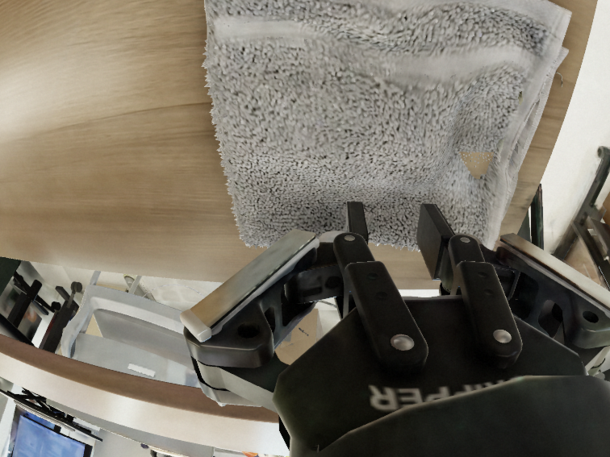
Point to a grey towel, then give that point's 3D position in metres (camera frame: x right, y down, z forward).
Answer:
(369, 68), at (0.027, -0.071, 0.142)

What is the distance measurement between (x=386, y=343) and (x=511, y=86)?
0.156 metres

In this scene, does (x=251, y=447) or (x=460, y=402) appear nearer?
(x=460, y=402)

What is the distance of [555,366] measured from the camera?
0.068 metres

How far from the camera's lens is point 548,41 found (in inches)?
4.83

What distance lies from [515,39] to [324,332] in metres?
1.757

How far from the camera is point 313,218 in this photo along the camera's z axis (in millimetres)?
207

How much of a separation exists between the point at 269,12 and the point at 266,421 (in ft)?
0.644

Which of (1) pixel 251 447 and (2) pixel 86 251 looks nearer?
(1) pixel 251 447

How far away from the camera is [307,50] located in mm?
139

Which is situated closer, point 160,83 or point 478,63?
point 478,63

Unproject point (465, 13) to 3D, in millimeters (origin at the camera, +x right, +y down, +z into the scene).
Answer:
(72, -100, 128)

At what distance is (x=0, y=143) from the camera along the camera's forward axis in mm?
214

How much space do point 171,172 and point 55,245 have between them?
0.194 m

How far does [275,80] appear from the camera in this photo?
0.149m

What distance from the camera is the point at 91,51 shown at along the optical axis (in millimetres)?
162

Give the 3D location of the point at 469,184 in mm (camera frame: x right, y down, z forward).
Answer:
(100, -27, 196)

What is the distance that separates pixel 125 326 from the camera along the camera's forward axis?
37.90 inches
